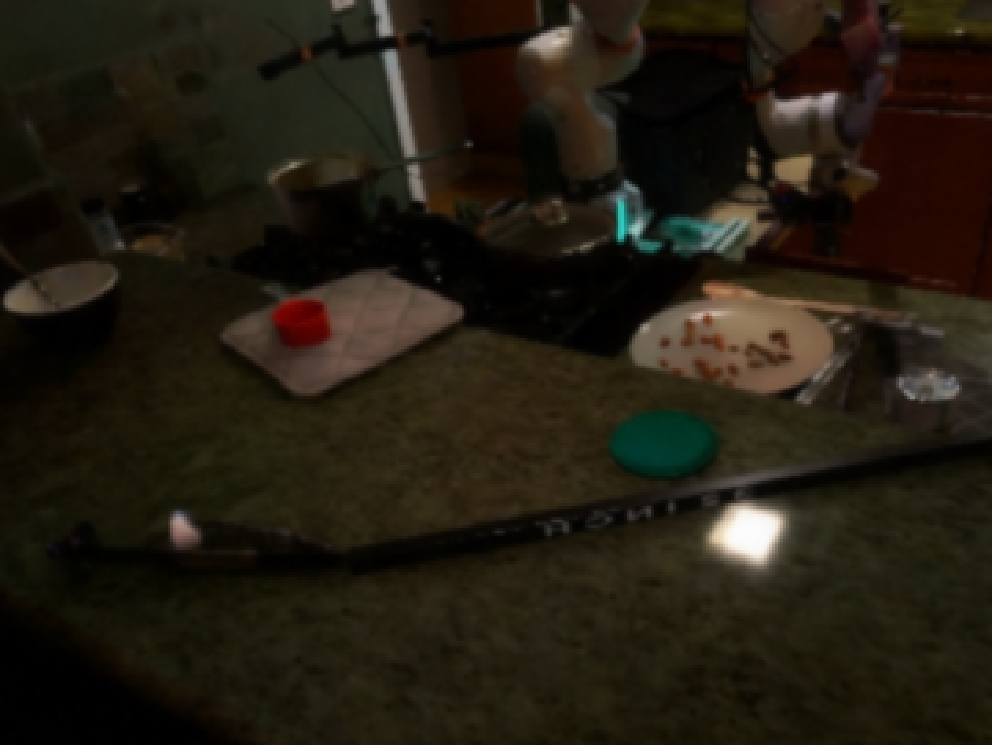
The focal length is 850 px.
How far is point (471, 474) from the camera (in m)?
0.70
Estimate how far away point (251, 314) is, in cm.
93.7
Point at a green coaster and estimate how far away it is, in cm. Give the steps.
Position in the image: (680, 449)
Endpoints: (610, 445), (719, 445)
Size in pixels = 719 - 610 = 109 px
Physical size ≈ 9.0 cm
Distance from the camera = focal length × physical size / size in pixels = 850 × 9.0 / 109 = 70.2 cm
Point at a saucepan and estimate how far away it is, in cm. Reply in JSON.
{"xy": [314, 207], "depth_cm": 137.2}
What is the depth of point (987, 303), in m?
1.17
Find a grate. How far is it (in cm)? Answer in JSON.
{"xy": [474, 303], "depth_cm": 118.6}
